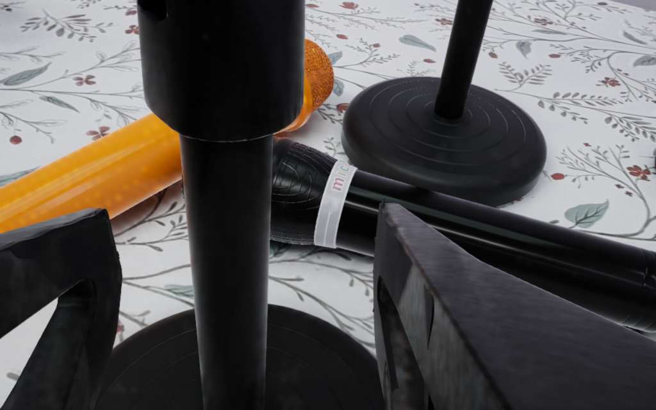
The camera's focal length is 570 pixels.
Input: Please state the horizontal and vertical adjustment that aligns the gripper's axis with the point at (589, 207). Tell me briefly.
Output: Move the gripper 0.151 meters right and 0.095 meters down.
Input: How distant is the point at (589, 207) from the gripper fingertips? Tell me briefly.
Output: Distance is 0.243 meters.
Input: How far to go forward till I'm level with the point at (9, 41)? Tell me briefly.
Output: 0.297 meters in the pointing direction.
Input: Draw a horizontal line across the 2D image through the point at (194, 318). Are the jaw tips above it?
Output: Yes.
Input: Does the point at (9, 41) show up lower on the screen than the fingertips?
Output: No.
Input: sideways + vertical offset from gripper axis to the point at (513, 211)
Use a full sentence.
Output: It's 0.109 meters right and 0.092 meters down in the gripper's frame.
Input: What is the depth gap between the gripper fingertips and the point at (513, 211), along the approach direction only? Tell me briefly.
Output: Approx. 0.157 meters.
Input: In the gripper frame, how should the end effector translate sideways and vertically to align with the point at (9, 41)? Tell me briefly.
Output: You'd move 0.199 meters left and 0.046 meters down.
